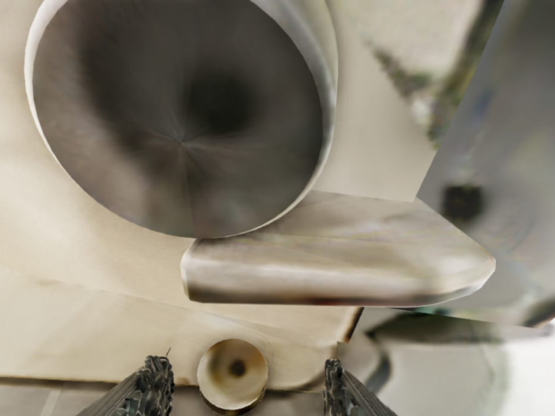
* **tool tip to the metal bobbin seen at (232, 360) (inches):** 1.1
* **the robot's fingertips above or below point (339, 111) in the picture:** below
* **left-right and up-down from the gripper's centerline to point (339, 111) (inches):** 0.8 right / 2.7 up
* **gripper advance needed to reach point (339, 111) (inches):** 0.2
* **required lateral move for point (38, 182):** left
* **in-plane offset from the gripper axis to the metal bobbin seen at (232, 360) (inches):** 0.2 left / 0.5 down
